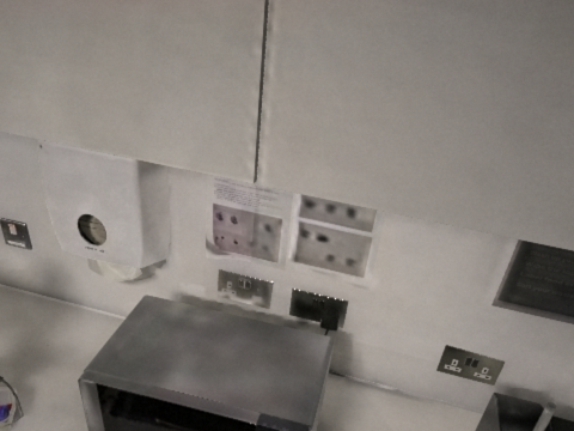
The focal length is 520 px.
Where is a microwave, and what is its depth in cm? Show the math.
Pixel: (230, 396)
Opposite edges: (84, 369), (317, 425)
Size in the image = sqrt((317 - 84)**2 + (425 - 369)**2) = 240 px
Physical size ~ 45.6 cm
Depth = focal length * physical size / size in the image = 520 * 45.6 / 240 = 98.8 cm
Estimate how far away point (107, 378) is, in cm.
99.1
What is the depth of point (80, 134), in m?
0.890
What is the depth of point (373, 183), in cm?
79.9
